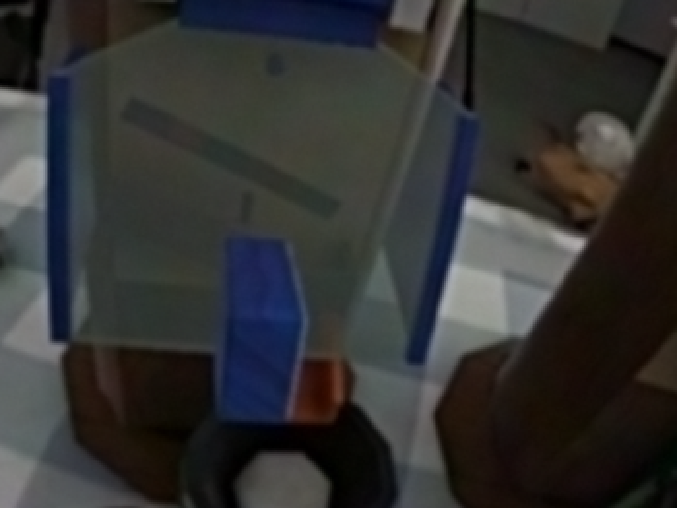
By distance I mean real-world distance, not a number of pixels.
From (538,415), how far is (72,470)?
0.205 metres

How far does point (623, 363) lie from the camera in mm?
188

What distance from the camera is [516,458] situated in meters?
0.242

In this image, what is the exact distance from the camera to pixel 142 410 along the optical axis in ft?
0.693

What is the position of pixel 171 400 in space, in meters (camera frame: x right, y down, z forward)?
(-0.064, 0.057, 0.209)

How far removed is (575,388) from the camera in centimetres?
21.0

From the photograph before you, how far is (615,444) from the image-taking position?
0.688ft

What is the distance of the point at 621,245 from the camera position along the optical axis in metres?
0.191

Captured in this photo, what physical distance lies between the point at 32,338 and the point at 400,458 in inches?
7.84

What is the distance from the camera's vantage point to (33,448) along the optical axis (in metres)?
0.219

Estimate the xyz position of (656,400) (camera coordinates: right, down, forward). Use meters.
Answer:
(0.123, 0.053, 0.190)

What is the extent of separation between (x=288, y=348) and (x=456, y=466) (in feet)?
0.665

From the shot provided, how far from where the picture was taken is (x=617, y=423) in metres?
0.201

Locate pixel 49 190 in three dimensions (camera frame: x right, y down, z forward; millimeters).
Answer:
(-56, -13, 100)

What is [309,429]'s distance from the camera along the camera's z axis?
18.6cm
